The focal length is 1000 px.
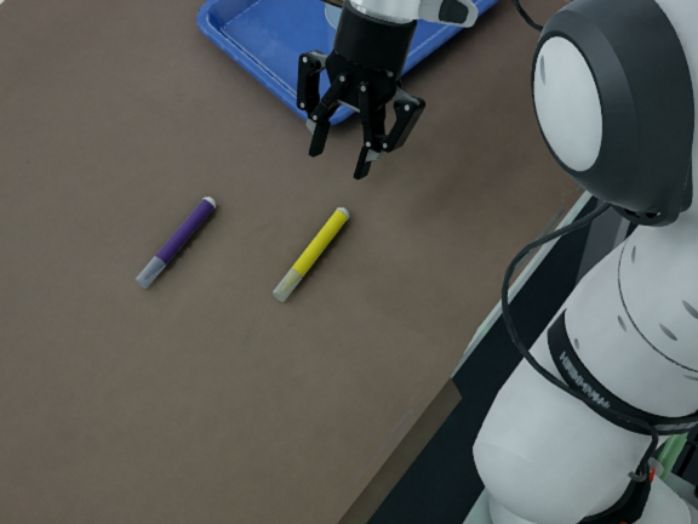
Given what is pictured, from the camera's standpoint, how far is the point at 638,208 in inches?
20.21

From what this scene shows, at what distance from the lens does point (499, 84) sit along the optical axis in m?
1.214

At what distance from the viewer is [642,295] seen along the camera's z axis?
579mm

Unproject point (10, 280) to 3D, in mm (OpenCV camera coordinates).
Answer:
(-383, 21, 1122)

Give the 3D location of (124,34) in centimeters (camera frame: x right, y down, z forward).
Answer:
(-29.3, -29.6, 129.8)

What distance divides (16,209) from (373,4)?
1.676ft

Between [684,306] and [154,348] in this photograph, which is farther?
[154,348]

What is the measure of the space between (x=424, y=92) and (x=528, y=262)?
262mm

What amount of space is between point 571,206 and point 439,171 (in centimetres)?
15.4

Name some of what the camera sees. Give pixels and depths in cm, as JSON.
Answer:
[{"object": "yellow pen", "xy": [321, 239], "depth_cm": 110.2}, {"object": "purple pen", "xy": [199, 216], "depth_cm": 113.0}]

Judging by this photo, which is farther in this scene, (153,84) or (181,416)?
(153,84)

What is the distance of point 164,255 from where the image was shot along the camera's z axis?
1.107 meters

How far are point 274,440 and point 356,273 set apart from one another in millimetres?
208

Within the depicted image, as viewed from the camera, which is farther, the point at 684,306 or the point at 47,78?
the point at 47,78

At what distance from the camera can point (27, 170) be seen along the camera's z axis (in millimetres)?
1198

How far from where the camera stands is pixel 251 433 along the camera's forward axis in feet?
3.323

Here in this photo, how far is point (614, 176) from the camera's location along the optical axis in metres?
0.490

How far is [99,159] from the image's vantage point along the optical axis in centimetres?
119.9
